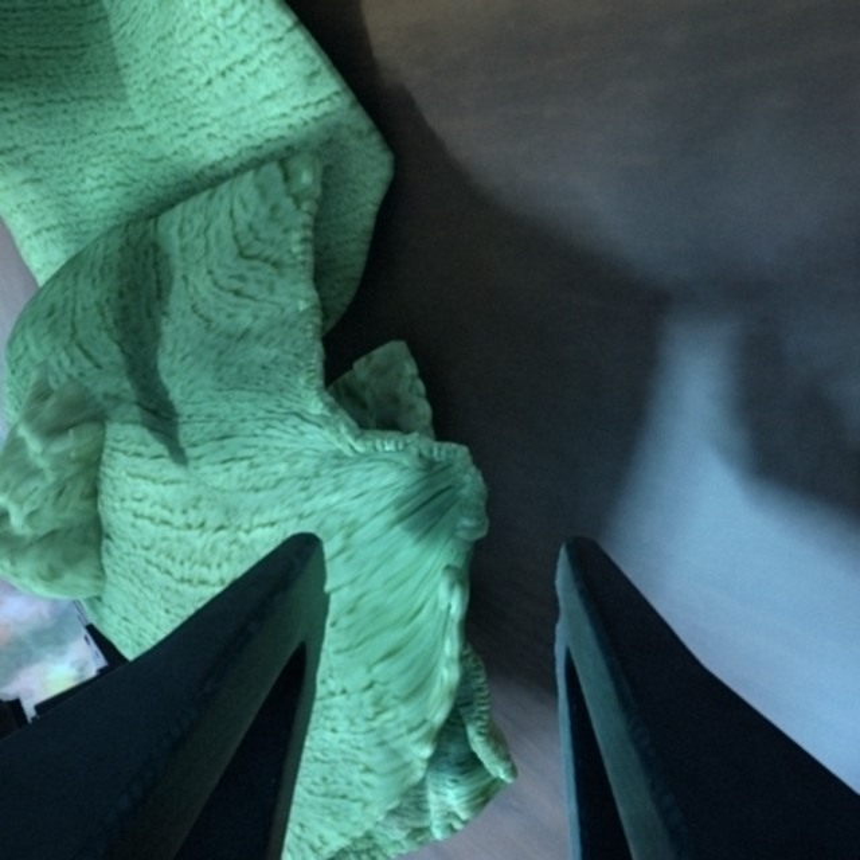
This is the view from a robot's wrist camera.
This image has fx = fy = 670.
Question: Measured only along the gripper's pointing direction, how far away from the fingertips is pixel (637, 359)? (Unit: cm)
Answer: 3.0 cm

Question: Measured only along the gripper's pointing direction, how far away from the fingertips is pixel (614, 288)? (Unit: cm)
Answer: 3.6 cm

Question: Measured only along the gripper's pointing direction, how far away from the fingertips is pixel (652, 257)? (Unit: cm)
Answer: 3.2 cm

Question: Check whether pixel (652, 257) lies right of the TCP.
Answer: yes

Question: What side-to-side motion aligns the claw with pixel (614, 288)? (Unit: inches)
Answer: right: 1.0 in

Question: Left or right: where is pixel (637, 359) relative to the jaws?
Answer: right

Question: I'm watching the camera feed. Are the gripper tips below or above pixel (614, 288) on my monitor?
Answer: below

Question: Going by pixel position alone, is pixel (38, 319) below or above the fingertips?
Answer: above

